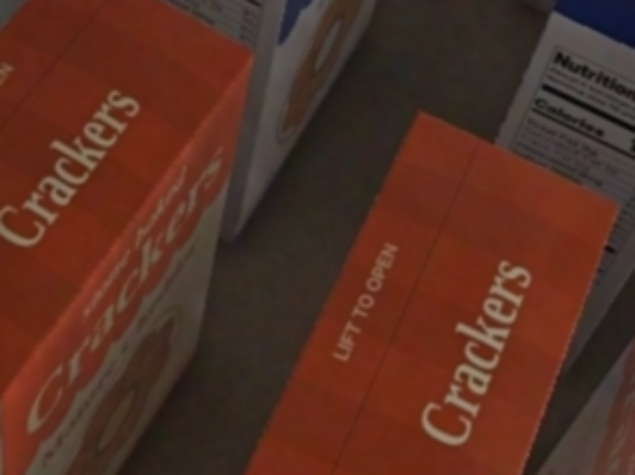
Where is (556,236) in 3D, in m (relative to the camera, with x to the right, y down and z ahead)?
(0.070, 0.000, 0.467)

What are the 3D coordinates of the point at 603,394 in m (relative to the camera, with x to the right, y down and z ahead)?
(0.099, 0.054, 0.556)

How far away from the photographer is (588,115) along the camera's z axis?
546 millimetres

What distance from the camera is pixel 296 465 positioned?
1.372 feet

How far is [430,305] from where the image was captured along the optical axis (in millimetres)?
448

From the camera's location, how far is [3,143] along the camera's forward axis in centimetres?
45.1

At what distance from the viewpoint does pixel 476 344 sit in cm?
44.4

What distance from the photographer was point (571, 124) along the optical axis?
21.78 inches

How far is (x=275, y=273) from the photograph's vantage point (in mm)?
693

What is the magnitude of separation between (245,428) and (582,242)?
0.744 feet

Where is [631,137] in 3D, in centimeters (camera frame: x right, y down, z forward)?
(10.7, -3.4, 54.5)

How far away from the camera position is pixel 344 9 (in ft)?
2.21

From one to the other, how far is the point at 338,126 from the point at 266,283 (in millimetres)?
92

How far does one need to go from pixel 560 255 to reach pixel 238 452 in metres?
0.23

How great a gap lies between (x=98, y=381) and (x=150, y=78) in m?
0.10

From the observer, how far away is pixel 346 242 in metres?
0.71
